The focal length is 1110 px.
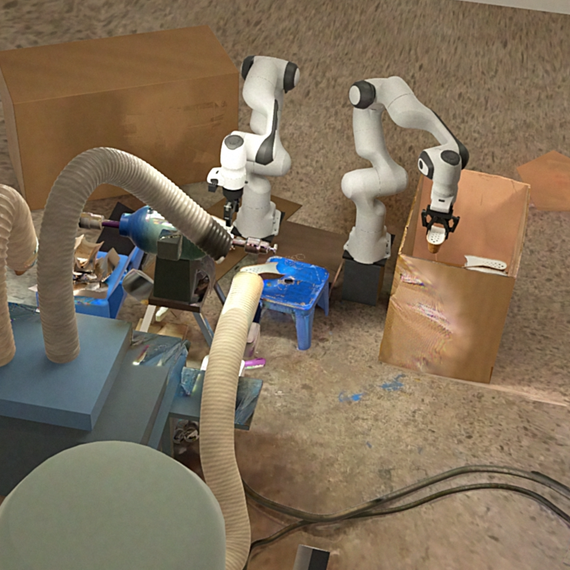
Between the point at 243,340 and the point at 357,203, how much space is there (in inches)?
33.76

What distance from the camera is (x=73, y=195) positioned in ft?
10.594

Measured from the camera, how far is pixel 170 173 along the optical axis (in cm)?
498.0

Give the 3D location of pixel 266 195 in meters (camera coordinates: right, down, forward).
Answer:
(-0.071, -0.344, 4.320)

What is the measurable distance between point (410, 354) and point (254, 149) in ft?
3.149

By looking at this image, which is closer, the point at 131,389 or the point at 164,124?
the point at 131,389

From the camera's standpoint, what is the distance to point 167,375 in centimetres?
357.0

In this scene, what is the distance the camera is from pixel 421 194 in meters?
4.384

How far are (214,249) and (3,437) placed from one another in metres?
0.894

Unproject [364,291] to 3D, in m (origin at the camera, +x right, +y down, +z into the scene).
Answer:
(0.316, 0.027, 4.419)

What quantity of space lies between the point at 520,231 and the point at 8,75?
2190 millimetres

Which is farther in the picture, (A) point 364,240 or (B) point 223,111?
(B) point 223,111

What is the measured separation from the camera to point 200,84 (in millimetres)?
4750

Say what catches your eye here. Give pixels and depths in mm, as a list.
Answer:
- ribbed hose (86, 166): 3269 mm
- tan hose (223, 361): 3512 mm

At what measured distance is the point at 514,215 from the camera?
4.363 meters

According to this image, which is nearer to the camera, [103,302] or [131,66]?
[103,302]

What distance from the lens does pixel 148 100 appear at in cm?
471.0

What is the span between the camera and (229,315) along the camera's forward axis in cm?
362.2
